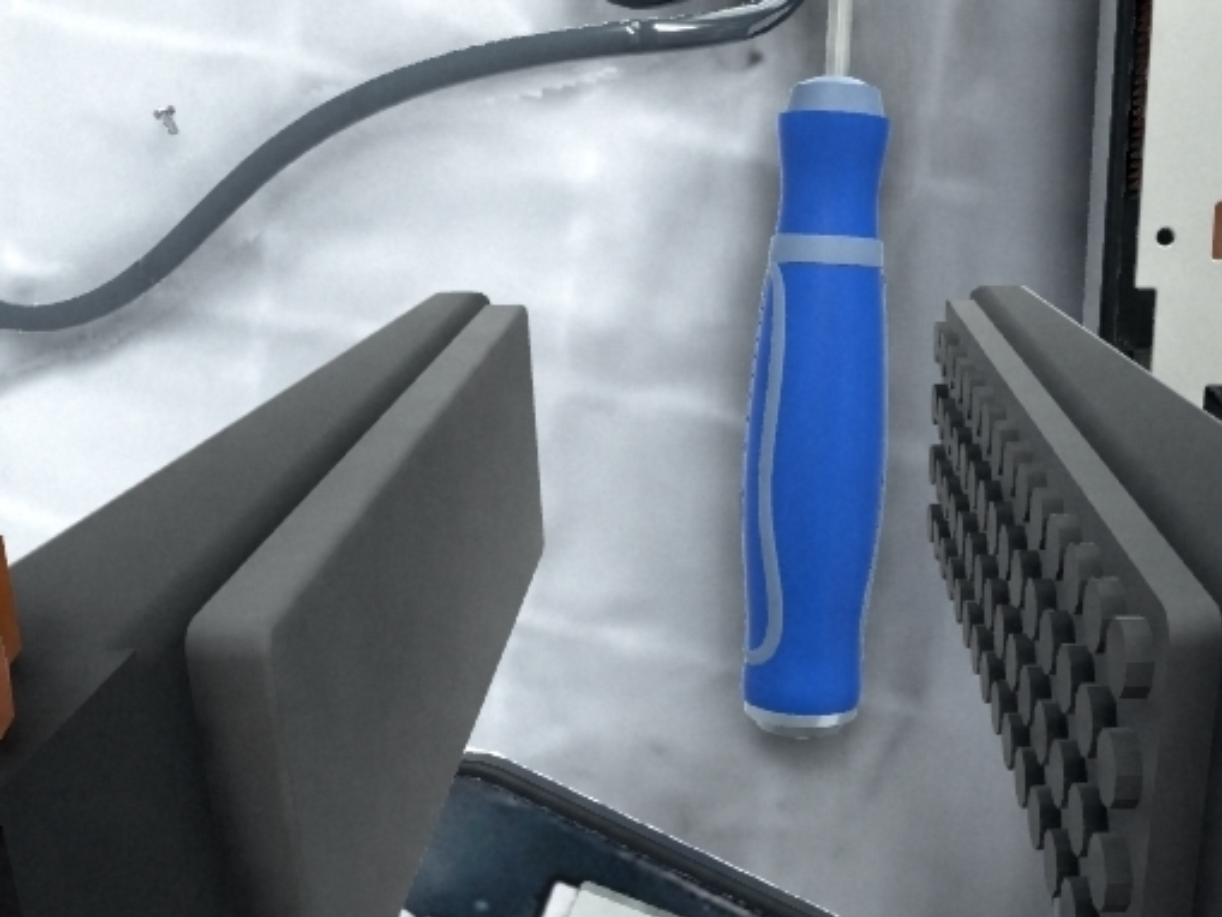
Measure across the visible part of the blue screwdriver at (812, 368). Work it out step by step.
Physical span ≈ 2.0 cm
Edge pixels: (751, 365), (888, 373)
Span in the image = √((888 − 751)² + (373 − 365)²) = 137 px
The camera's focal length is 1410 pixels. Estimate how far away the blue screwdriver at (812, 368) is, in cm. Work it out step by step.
Depth = focal length × physical span / span in the image = 1410 × 2.0 / 137 = 20.6 cm
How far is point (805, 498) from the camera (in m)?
0.206
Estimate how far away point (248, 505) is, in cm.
6.0
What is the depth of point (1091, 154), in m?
0.215
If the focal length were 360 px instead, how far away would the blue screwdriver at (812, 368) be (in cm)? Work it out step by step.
Depth = focal length × physical span / span in the image = 360 × 2.0 / 137 = 5.3 cm
